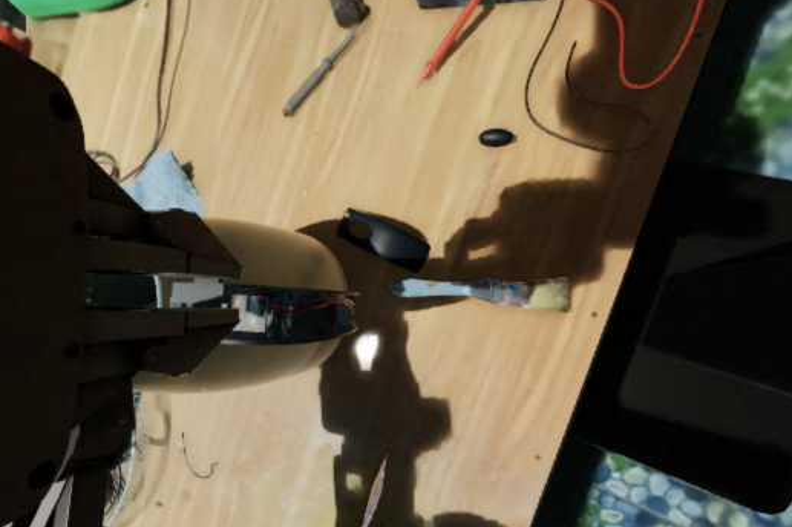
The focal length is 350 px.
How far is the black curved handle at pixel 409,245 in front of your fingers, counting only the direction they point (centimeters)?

17.7 centimeters

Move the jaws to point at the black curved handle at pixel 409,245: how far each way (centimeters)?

right 8.8 centimeters and up 4.8 centimeters

